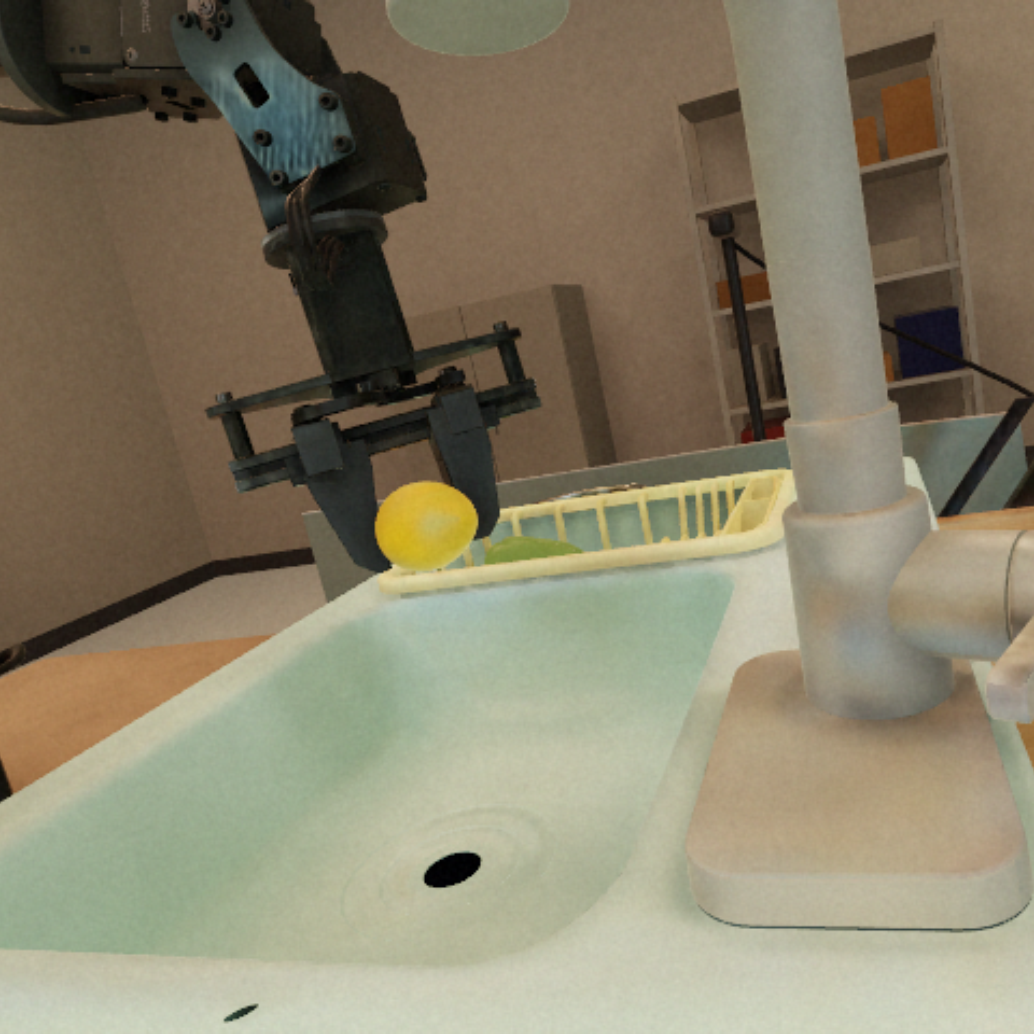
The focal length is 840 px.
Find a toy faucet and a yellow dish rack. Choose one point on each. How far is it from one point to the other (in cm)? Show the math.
Toy faucet: at (899, 841), depth ≈ 12.7 cm
Yellow dish rack: at (755, 515), depth ≈ 38.7 cm
Gap in the image plane ≈ 5.4 cm
Depth gap = 38.7 - 12.7 = 26.0 cm
Distance = sqrt(gap in the image plane^2 + depth gap^2) = sqrt(5.4^2 + 26.0^2) = 26.6 cm
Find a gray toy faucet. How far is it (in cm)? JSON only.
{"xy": [929, 602], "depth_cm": 15.3}
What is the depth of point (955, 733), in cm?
15.4
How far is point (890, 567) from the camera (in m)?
0.158
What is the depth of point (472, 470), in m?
0.273
